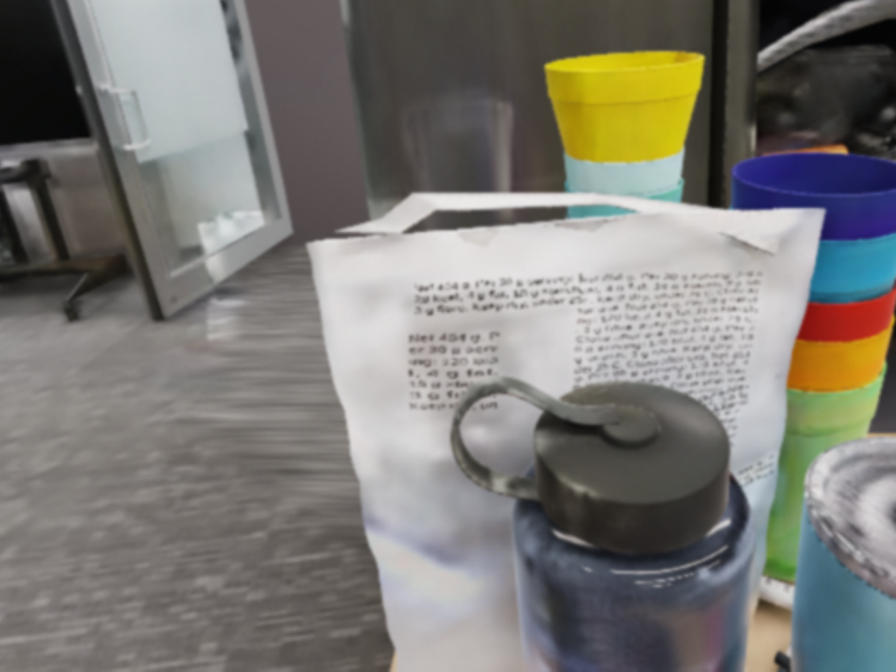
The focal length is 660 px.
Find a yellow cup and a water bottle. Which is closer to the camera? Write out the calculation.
Yellow cup: at (603, 110), depth ≈ 34.3 cm
Water bottle: at (652, 468), depth ≈ 22.0 cm
Depths: 22.0 < 34.3
Closer: water bottle
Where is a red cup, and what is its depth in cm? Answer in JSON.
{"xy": [816, 321], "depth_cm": 33.7}
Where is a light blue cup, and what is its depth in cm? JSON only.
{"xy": [879, 260], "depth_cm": 32.5}
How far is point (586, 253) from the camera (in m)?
0.277
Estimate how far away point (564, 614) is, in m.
0.224
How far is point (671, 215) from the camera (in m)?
0.278
